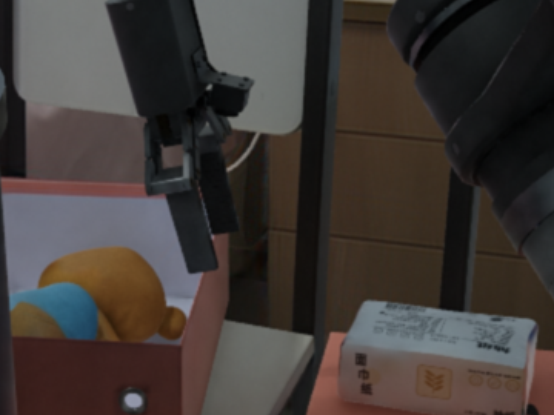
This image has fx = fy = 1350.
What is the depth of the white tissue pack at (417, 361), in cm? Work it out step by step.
Real size ≈ 13.9 cm
Edges: (340, 352), (532, 375)
Size in the image = √((532 - 340)² + (375 - 352)²) = 193 px
Depth = focal length · real size / size in the image = 1350 · 13.9 / 193 = 97.2 cm
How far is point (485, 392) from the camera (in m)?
0.97
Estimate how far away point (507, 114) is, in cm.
51.0
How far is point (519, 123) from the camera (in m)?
0.52
